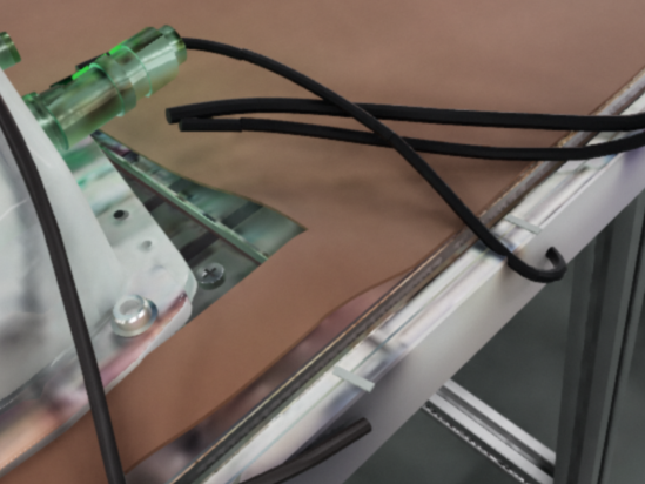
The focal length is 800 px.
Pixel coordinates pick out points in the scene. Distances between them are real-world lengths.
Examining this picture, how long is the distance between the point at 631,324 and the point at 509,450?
29.8 centimetres

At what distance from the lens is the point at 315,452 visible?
0.263 m

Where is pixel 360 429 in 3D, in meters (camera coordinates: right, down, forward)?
(0.013, 0.063, 0.272)

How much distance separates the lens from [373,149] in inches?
14.45

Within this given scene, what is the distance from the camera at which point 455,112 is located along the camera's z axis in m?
0.341

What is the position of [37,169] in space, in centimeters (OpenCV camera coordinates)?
(-8.9, -2.3, 24.8)

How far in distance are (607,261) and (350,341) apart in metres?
0.313

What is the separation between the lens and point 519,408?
1.105 meters

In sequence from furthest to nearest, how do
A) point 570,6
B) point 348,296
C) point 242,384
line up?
point 570,6 > point 348,296 > point 242,384

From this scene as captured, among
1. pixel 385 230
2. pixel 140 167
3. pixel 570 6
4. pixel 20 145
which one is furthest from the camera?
pixel 570 6

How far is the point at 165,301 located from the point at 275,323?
0.040m

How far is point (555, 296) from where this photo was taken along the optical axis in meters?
1.228

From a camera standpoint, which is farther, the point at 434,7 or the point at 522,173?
the point at 434,7

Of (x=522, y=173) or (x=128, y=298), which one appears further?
(x=522, y=173)

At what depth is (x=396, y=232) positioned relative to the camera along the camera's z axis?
326 millimetres

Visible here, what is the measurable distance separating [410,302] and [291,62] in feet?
0.593

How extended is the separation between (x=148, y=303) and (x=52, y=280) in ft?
0.116

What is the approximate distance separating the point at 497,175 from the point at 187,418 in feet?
0.551

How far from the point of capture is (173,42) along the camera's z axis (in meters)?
0.313

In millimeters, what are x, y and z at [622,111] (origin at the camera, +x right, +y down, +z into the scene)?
(138, -60, 365)

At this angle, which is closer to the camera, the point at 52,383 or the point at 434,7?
the point at 52,383

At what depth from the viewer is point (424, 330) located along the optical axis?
29.4 cm

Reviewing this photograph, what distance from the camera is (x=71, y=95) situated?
297mm
